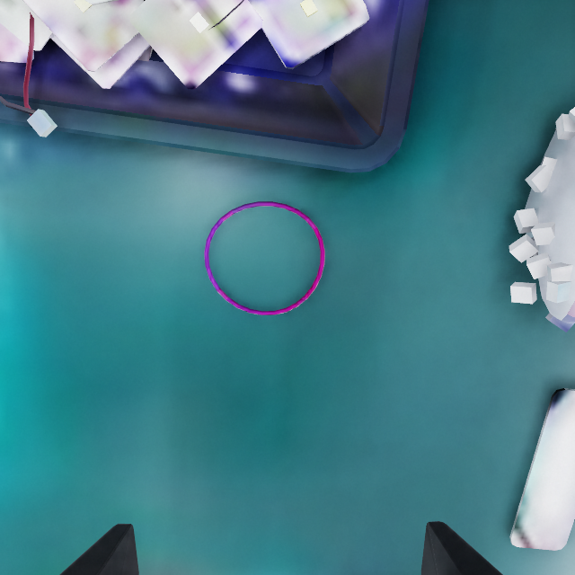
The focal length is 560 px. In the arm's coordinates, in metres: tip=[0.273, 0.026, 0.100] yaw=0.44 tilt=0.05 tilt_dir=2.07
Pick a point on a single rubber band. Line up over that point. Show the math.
Single rubber band: pixel (211, 233)
Spot straight below the gripper: (281, 372)
Gap right in the image ≈ -0.019 m
Gap up in the image ≈ 0.043 m
Image right, in the arm's axes = (cos(yaw), sin(yaw)) = (cos(0.44), sin(0.44)) = (0.905, 0.426)
Image up, in the arm's axes = (-sin(yaw), cos(yaw)) = (-0.426, 0.905)
Move = gap right × image right + gap up × image up = -0.019 × (0.905, 0.426) + 0.043 × (-0.426, 0.905) = (-0.036, 0.031) m
Goal = tip + move = (0.273, 0.026) + (-0.036, 0.031) = (0.237, 0.057) m
Length of the move = √((-0.036)² + 0.031²) = 0.048 m
Lined up before the move (within 0.02 m)? 0.048 ≥ 0.02, so no
